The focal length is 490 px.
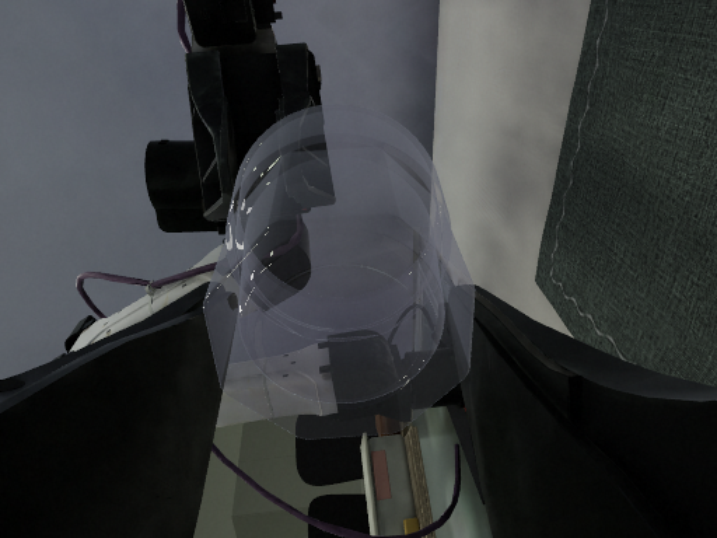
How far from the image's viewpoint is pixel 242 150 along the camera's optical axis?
0.999 ft

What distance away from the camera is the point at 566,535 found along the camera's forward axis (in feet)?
0.26

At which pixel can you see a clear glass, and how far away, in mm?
(317, 273), 108 mm

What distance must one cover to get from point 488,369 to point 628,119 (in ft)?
0.65

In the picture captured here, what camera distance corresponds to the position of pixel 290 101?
0.906 feet

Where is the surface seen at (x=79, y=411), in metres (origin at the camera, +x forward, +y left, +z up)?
(0.069, 0.040, -0.020)

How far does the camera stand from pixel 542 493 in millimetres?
86

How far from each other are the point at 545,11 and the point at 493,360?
309 mm

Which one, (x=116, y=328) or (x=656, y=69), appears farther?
(x=116, y=328)

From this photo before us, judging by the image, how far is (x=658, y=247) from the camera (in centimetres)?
23.5

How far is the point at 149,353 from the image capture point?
0.293 ft

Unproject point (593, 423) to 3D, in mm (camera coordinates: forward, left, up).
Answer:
(76, -37, -24)

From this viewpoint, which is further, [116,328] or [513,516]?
[116,328]

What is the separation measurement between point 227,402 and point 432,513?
55.5cm

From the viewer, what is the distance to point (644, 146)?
0.24 metres

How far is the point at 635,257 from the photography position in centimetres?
25.3

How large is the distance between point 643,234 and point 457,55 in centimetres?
35.0

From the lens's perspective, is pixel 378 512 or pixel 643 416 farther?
pixel 378 512
